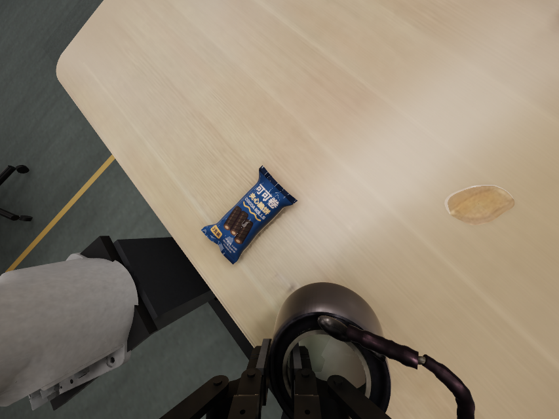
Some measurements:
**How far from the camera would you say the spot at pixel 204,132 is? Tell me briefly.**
The estimated depth of the spot at pixel 204,132 from the camera is 313 mm.

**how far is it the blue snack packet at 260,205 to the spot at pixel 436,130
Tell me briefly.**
Straight-line distance, the blue snack packet at 260,205 to the spot at pixel 436,130: 228 mm.

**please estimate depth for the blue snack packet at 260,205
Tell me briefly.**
Measured from the camera, the blue snack packet at 260,205 is 246 mm away.

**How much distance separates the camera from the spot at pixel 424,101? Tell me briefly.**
Measured from the camera, the spot at pixel 424,101 is 236 mm away.

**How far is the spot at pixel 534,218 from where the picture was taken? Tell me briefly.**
Measured from the camera, the spot at pixel 534,218 is 197 mm away.

